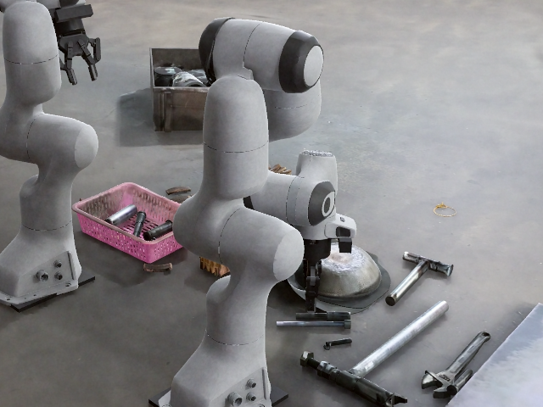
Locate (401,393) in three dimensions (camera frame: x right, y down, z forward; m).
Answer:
(0.252, 0.368, 1.969)

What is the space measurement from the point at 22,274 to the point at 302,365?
64.6 centimetres

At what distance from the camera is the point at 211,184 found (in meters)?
1.712

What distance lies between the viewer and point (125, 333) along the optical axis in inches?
83.54

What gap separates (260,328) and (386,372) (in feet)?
1.062

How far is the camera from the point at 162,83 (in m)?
3.349

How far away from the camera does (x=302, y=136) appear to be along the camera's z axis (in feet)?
10.199

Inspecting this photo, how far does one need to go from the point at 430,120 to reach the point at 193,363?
5.363 feet

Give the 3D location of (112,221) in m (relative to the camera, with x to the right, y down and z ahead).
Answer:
(-0.392, 0.045, 2.504)

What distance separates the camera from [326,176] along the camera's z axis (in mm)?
2023

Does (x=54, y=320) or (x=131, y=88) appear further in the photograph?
(x=131, y=88)

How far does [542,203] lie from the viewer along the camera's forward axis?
9.017 ft

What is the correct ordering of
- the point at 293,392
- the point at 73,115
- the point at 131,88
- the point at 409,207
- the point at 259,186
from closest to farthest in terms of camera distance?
the point at 259,186 → the point at 293,392 → the point at 409,207 → the point at 73,115 → the point at 131,88

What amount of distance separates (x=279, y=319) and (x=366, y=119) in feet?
4.010

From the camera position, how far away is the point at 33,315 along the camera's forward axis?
217.4cm

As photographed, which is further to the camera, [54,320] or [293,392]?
[54,320]

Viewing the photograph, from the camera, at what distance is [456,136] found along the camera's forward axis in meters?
3.155
